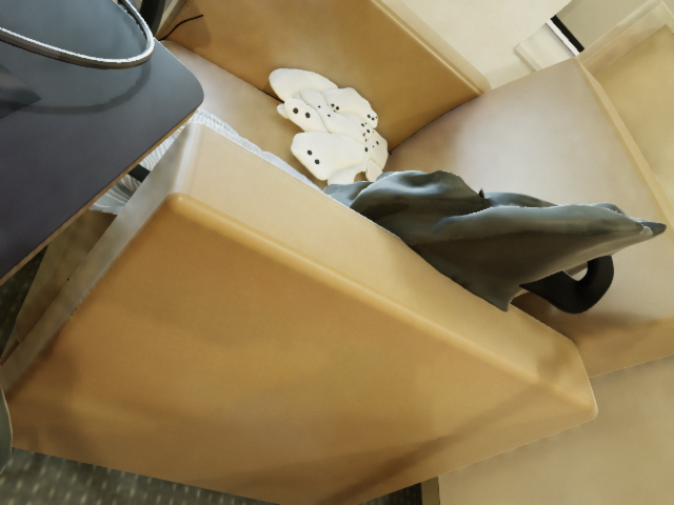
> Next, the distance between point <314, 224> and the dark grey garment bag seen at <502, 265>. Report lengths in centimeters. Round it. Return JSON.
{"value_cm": 23}
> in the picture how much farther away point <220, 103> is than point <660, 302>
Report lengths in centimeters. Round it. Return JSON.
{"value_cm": 21}
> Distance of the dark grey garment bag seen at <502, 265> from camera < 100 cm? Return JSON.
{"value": true}
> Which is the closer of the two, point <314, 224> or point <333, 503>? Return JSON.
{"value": "point <314, 224>"}
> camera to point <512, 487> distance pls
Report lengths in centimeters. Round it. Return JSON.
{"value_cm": 90}
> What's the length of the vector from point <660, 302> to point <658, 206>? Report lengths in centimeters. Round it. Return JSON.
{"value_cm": 16}
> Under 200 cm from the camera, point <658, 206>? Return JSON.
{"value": true}
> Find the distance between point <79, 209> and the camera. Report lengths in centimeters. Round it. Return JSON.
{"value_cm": 28}
